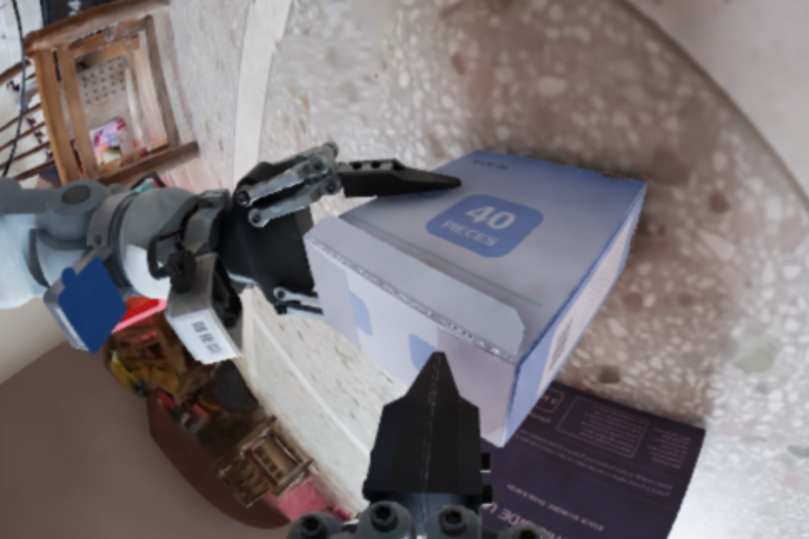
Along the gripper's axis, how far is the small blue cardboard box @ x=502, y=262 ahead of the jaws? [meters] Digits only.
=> 0.030
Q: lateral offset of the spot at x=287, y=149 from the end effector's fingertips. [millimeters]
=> 201 left
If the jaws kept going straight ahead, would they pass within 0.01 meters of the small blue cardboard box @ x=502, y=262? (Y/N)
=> N.
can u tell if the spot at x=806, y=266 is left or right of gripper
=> right
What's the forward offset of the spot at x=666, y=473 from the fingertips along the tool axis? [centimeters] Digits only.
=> 3.8
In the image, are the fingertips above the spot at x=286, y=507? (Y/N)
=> Y.
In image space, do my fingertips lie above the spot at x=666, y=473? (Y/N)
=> Y.
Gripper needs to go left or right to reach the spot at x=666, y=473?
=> right
